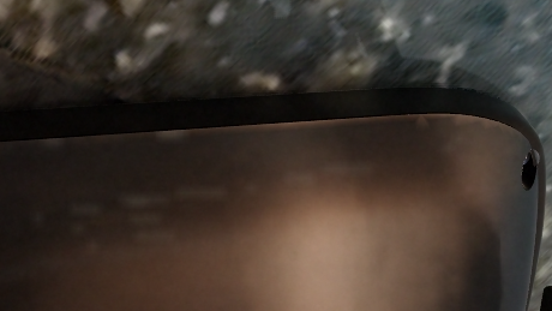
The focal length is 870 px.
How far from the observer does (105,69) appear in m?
0.163

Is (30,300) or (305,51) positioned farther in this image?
(305,51)

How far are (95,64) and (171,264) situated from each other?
41mm

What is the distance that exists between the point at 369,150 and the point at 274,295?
0.032 metres

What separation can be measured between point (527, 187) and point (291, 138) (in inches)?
1.97

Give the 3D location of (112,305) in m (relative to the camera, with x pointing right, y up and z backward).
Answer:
(-0.028, -0.026, -0.149)

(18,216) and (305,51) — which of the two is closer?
(18,216)

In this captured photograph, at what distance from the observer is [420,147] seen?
163 mm

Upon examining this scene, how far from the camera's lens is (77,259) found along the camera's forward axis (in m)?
0.148

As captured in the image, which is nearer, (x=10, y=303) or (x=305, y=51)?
(x=10, y=303)

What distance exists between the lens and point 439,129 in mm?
165

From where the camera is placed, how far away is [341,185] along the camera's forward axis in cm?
15.8

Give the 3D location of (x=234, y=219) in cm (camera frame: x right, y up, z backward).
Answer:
(-0.7, -1.1, -15.4)

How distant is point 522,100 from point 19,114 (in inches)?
4.04

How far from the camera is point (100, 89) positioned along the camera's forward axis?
16.5 cm

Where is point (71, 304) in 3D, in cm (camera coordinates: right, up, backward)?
(-3.5, -2.5, -14.8)

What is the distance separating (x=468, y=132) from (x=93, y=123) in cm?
7.1

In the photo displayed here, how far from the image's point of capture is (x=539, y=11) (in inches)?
6.82

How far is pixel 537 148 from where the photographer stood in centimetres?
17.6

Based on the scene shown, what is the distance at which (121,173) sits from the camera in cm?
15.3

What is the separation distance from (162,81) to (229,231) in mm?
33
